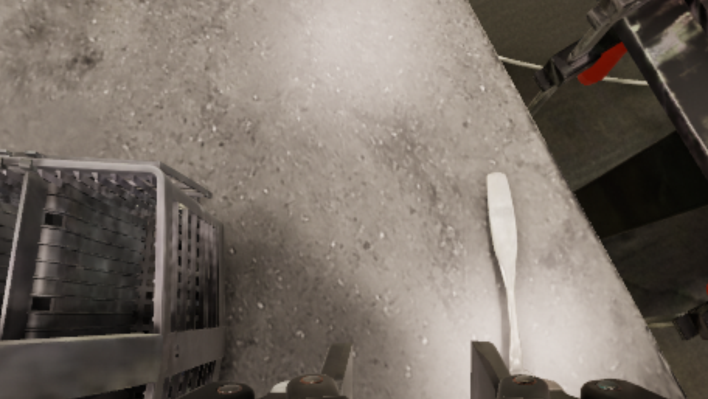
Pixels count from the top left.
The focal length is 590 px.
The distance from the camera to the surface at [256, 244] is 355 mm.
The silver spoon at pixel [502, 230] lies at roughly 343 mm from the camera.
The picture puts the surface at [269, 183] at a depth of 361 mm.
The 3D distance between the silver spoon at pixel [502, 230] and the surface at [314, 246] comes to 111 mm.
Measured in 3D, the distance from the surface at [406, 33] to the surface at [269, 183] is 129 mm.
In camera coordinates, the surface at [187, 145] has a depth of 368 mm.
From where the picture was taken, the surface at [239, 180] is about 362 mm away.
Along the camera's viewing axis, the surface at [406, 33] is 377 mm out.
